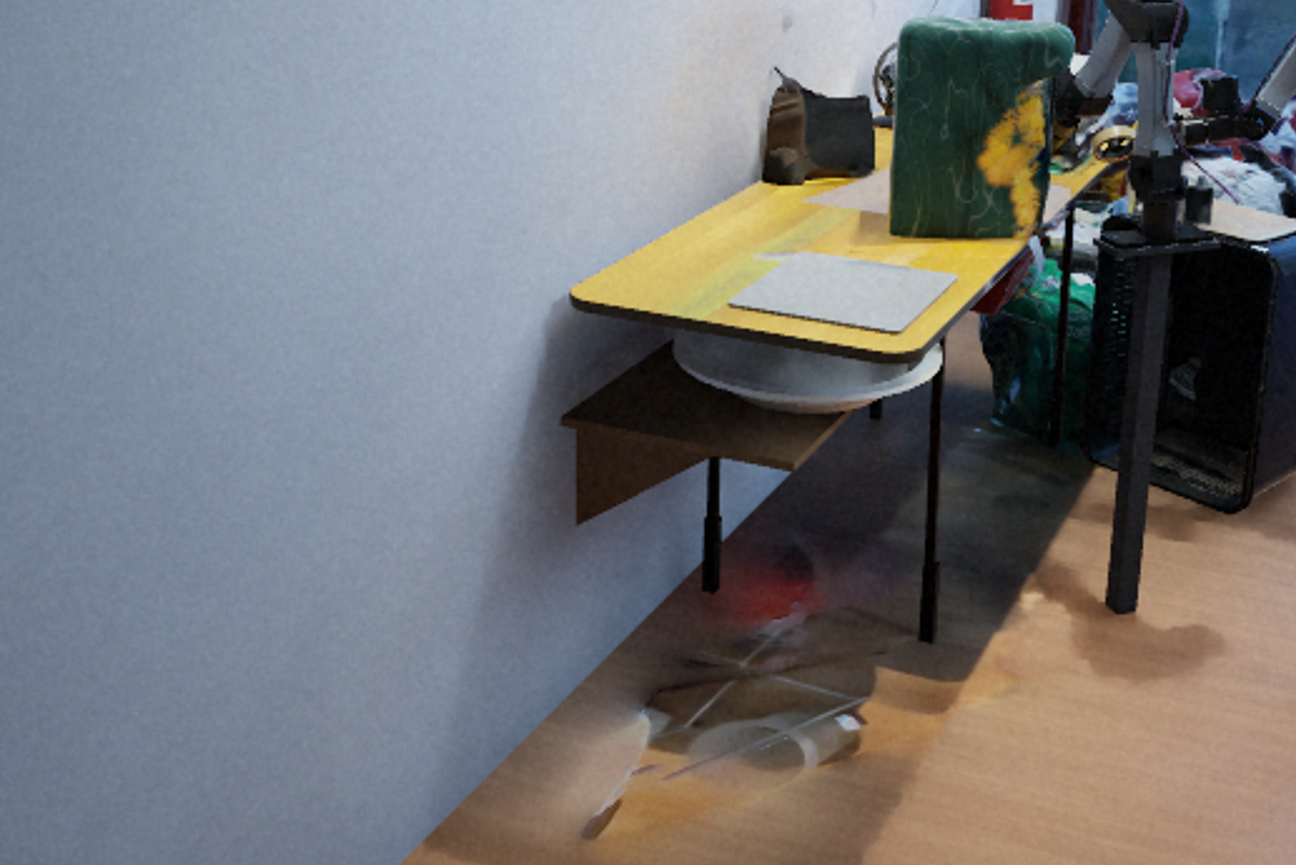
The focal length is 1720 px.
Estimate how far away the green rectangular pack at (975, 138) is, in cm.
294.2
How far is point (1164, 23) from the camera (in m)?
2.917
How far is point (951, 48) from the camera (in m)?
2.861
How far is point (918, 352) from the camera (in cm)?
243.7
